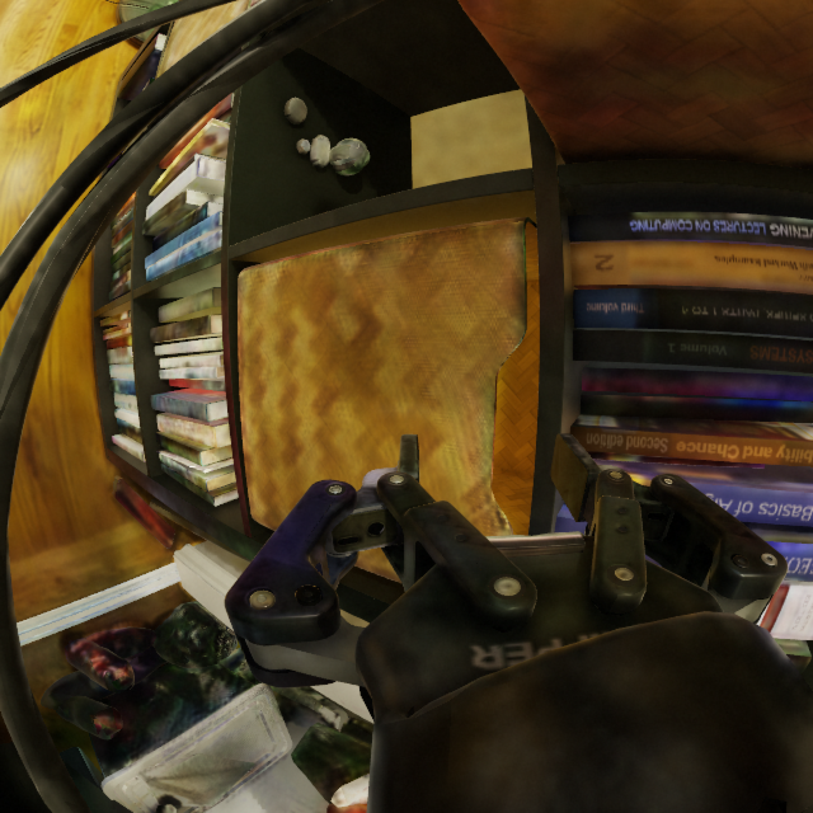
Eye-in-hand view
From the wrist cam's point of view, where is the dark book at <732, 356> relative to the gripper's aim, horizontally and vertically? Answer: Right: 0.166 m / up: 0.041 m
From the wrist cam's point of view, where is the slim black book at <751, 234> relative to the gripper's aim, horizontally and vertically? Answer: Right: 0.175 m / up: 0.119 m
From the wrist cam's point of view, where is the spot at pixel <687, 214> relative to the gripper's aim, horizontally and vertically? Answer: Right: 0.139 m / up: 0.126 m
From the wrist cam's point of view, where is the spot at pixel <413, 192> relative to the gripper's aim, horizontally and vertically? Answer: Left: 0.033 m / up: 0.135 m
